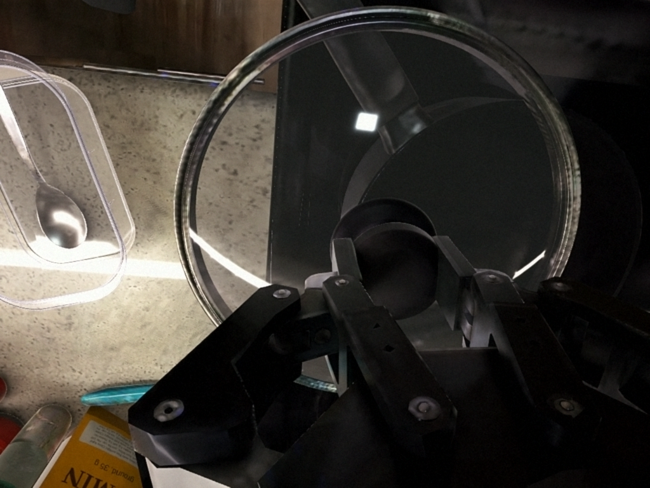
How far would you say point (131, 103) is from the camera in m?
0.36

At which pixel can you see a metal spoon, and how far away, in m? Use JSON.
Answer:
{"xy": [66, 234], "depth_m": 0.390}

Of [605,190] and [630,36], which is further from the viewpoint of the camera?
[630,36]

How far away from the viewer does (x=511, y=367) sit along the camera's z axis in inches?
3.43

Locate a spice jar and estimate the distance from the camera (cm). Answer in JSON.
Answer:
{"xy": [25, 459], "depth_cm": 40.3}

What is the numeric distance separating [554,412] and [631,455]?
0.047ft

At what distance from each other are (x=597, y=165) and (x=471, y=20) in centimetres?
13.3

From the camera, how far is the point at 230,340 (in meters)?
0.10

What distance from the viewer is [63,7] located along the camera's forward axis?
1.06 metres

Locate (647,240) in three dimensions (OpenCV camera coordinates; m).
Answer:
(0.292, -0.003, 0.377)

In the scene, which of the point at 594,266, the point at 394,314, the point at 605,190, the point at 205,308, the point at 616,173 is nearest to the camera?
the point at 394,314

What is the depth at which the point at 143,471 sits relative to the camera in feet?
0.28

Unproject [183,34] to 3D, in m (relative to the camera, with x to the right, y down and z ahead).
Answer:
(-0.373, -0.552, 1.101)

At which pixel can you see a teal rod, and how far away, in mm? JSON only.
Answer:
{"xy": [122, 394], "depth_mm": 453}

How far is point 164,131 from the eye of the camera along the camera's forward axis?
0.37m

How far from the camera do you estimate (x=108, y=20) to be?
108.0 centimetres

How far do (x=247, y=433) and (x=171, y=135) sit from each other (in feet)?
1.12

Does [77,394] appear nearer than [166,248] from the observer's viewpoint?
No

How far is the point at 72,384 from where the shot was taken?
462 millimetres

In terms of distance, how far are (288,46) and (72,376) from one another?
0.45 metres
